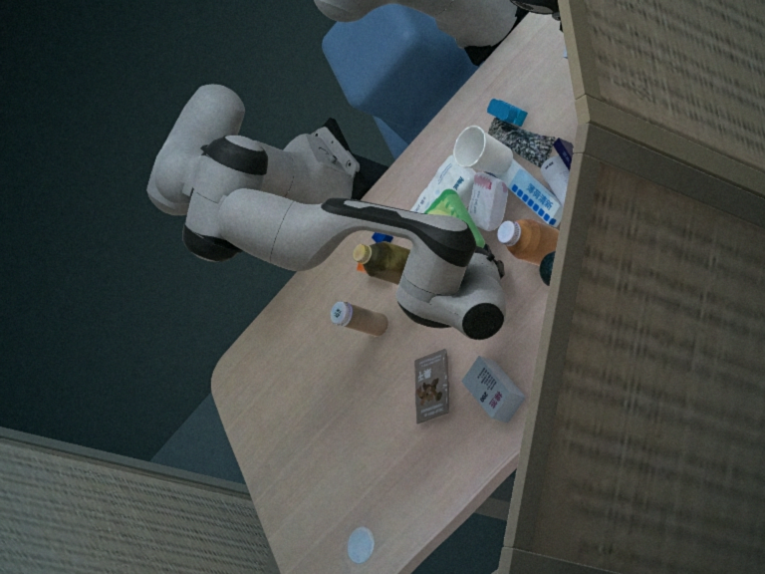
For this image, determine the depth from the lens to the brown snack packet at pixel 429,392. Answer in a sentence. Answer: Its depth is about 3.99 metres.
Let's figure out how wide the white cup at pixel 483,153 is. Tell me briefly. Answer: Best guess: 0.07 metres.
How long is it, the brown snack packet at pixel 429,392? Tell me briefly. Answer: About 0.12 metres.
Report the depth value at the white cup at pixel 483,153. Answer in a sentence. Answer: Its depth is about 3.90 metres.
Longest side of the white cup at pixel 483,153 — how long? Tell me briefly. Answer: Around 0.11 metres long.
